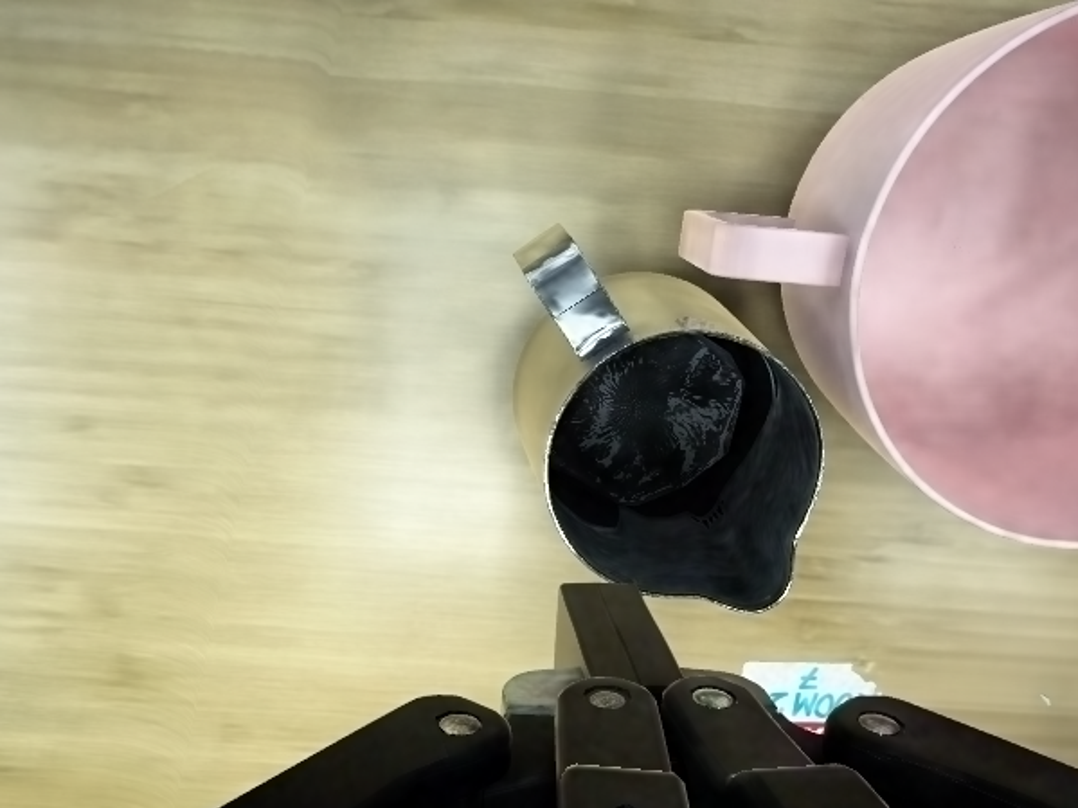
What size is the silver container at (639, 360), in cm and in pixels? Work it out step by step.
Physical span ≈ 8.2 cm
Edges: (586, 566), (709, 294)
Span in the image = sqrt((709 - 586)^2 + (566 - 294)^2) = 299 px
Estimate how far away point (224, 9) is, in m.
0.296
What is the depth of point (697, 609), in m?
0.360
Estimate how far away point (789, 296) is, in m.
0.291
